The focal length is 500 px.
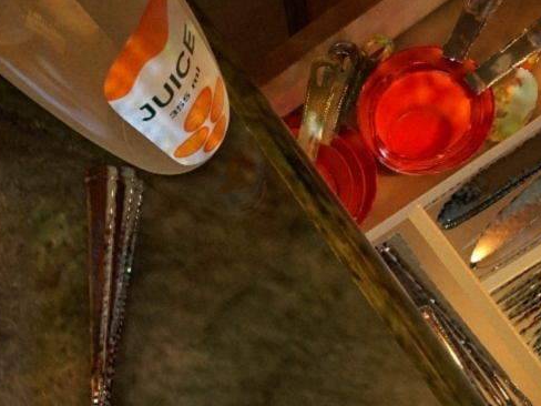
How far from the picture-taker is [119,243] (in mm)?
232

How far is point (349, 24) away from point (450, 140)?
10.9 cm

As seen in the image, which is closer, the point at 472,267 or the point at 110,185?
the point at 110,185

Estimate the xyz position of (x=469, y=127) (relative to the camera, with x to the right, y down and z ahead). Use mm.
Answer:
(125, -47, 336)

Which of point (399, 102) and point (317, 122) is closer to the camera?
point (317, 122)

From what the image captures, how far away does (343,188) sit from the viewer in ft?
1.202

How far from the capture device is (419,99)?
380mm

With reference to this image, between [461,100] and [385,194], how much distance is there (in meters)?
0.083

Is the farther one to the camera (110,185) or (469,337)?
(469,337)

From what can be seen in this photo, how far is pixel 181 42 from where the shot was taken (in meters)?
0.158

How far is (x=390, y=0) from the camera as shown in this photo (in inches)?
13.78

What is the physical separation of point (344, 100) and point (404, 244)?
11.1 centimetres

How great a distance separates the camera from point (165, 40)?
14.9 cm

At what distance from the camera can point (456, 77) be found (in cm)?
35.5

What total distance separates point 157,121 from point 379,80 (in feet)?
0.778

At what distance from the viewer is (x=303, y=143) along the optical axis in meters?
0.347

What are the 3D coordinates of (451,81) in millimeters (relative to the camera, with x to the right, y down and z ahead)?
(118, -79, 349)
